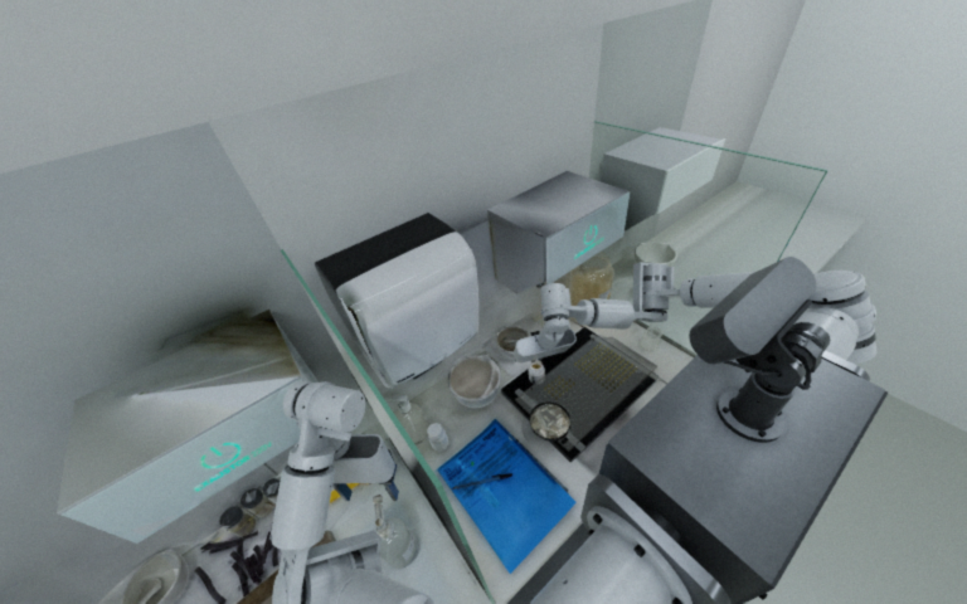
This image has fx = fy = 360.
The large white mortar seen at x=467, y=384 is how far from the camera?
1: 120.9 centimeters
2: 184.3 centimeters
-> 1
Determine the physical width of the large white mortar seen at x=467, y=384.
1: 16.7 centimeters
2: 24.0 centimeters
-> 1
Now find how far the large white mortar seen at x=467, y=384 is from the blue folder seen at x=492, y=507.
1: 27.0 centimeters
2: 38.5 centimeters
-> 2
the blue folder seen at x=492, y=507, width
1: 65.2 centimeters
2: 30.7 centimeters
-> 2
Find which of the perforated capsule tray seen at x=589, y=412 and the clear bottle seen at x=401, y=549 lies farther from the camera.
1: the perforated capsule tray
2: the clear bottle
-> 1
